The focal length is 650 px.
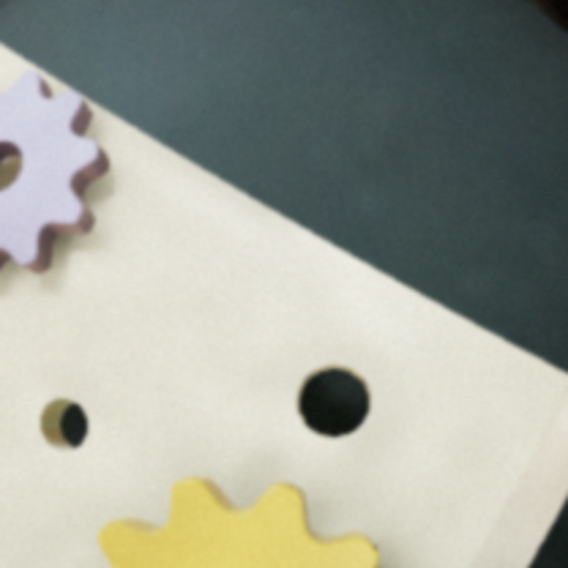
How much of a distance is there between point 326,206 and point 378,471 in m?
0.165

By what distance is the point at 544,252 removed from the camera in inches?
10.64

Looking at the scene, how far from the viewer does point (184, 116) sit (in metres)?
0.299

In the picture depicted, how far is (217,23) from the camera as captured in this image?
1.013 ft

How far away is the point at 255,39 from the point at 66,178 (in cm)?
18.9

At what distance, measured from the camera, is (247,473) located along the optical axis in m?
0.138

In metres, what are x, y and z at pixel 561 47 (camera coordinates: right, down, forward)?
(0.139, -0.115, 0.291)

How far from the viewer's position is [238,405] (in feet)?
0.463

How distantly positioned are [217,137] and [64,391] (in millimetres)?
177

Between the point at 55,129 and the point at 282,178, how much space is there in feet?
0.490

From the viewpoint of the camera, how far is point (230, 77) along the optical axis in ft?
0.988

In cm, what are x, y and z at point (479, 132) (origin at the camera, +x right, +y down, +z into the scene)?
(9.0, -6.8, 28.5)

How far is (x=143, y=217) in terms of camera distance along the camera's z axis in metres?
0.152

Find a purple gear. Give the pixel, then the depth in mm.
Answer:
(34, 118), 151 mm

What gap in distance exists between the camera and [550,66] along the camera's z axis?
0.948ft

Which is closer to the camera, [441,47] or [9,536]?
[9,536]
